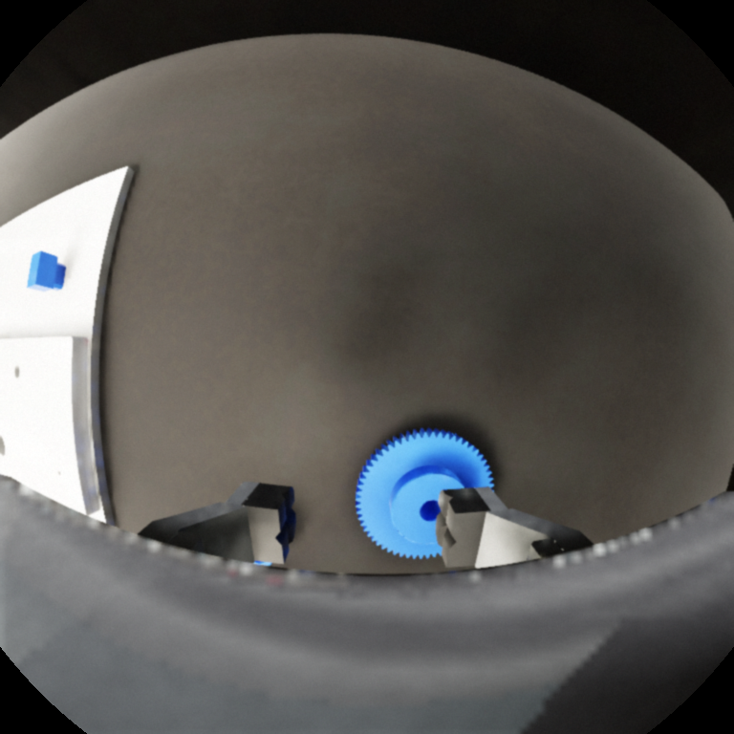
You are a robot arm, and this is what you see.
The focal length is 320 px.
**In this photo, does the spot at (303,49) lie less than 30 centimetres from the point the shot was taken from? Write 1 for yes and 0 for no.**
1

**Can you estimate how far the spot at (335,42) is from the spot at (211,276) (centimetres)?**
19.3 centimetres.

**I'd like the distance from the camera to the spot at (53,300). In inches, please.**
5.2 inches.

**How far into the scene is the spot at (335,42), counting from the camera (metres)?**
0.140 metres.

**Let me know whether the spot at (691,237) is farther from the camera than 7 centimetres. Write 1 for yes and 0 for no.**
1

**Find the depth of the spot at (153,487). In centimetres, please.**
14.0 centimetres.

